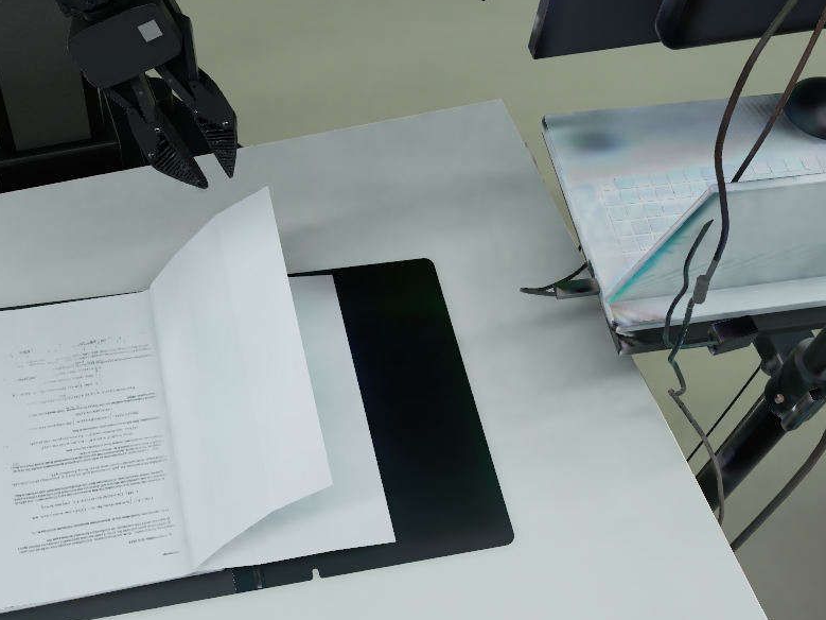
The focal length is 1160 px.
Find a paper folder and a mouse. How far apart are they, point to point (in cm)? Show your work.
Paper folder: at (151, 386), depth ~ 109.0 cm
Mouse: at (808, 99), depth ~ 117.1 cm
Offset in the image plane ~ 71.0 cm
Depth offset = 117.1 - 109.0 = 8.1 cm
Total distance = sqrt(offset in the image plane**2 + depth offset**2) = sqrt(71.0**2 + 8.1**2) = 71.5 cm
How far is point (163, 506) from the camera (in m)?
1.035
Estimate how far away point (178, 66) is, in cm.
91.7
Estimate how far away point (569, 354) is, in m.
1.186
